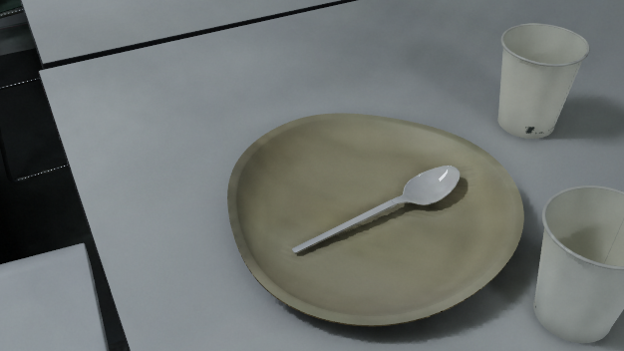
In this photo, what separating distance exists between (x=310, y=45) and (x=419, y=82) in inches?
5.68

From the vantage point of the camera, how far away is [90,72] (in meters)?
0.761

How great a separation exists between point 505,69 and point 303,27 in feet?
0.963

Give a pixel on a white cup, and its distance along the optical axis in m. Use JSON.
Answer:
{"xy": [536, 107], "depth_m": 0.634}

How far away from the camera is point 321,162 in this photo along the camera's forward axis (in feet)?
2.053

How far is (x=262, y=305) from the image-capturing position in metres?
0.505

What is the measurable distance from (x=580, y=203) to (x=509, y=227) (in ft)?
0.220

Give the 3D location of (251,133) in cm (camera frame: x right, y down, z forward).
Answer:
(-5.9, -4.2, 67.2)

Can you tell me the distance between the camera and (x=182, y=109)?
0.704m

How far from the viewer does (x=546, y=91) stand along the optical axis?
620 mm

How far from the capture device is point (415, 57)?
2.572ft

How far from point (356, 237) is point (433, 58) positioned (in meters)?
0.310

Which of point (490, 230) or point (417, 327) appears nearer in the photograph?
point (417, 327)

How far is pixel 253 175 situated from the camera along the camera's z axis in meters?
0.585

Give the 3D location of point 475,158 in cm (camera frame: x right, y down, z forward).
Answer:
(14.6, -1.6, 60.7)

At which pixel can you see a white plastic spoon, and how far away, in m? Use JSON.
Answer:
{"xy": [439, 187], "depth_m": 0.594}

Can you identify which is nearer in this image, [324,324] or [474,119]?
[324,324]

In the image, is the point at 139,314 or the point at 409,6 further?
the point at 409,6

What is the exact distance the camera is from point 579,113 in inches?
27.41
